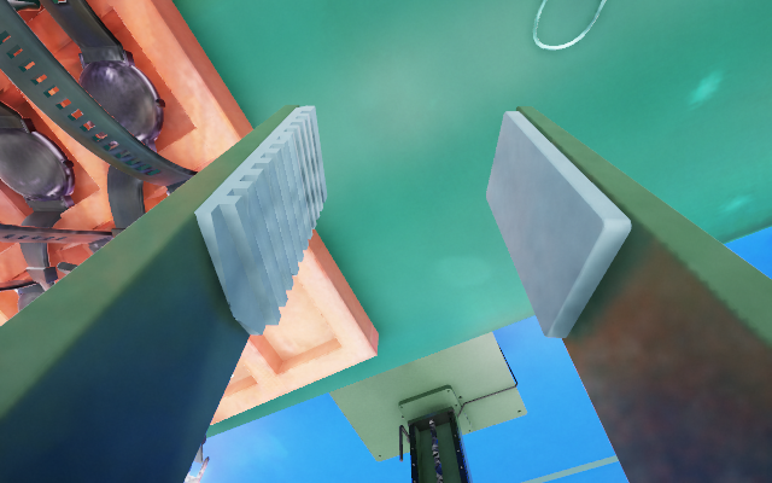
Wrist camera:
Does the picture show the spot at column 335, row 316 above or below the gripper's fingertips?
below

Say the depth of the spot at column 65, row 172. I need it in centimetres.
17.8

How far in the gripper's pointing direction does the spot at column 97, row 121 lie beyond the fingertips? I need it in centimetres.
5.6

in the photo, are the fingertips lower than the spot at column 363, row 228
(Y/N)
N

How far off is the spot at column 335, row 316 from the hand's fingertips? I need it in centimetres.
15.0

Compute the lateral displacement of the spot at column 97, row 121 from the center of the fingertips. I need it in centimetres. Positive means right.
-13.2

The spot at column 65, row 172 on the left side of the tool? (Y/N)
Y

